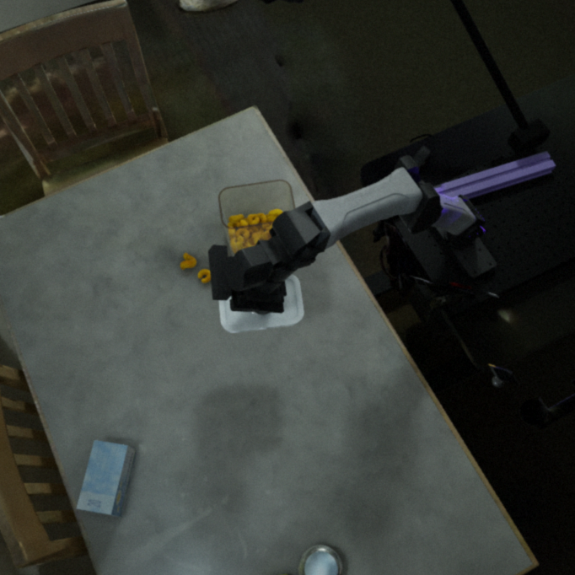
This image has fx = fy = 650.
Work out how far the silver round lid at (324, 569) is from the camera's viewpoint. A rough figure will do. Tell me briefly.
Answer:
Around 1.2 metres.
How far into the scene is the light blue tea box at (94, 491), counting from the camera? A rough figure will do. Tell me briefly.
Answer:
Roughly 1.2 metres.
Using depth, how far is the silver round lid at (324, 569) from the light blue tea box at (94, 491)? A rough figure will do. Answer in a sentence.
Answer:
I get 0.4 metres.
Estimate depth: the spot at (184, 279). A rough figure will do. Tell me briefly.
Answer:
About 1.5 metres.
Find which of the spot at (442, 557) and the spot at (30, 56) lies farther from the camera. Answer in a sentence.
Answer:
It's the spot at (30, 56).
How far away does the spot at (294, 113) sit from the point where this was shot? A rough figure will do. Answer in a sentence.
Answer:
The camera is 2.6 metres from the spot at (294, 113).
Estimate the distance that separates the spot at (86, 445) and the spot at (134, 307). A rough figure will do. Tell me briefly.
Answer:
Close to 0.3 metres.
